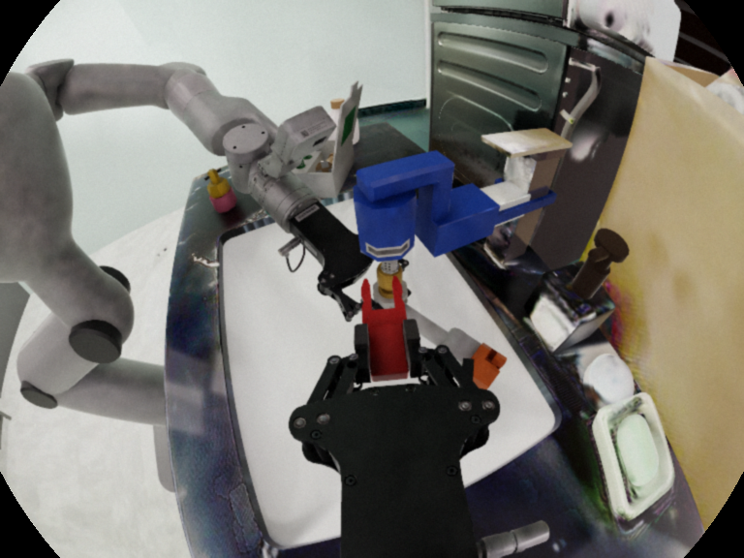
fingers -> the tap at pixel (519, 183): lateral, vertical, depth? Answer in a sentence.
Move the gripper 14.8 centimeters to the right, 7.1 centimeters up and 13.7 centimeters forward.
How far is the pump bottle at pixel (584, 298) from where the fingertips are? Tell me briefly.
20.1 centimeters away.
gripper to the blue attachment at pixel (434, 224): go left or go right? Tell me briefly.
Right, that's it.
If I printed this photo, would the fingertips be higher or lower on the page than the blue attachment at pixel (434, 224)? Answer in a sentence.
The fingertips are lower in the photo.
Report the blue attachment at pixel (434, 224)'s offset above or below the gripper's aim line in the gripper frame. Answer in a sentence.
The up/down move of the end effector in its own frame that lines it up with the blue attachment at pixel (434, 224) is 4.1 centimeters up.
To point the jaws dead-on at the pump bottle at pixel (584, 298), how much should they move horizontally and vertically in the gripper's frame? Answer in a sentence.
The sideways and vertical offset from the gripper's axis to the pump bottle at pixel (584, 298) is 19.6 centimeters to the right and 1.2 centimeters down.
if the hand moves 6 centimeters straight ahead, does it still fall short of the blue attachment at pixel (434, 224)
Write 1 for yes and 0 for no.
1
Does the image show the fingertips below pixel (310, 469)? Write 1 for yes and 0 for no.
0.
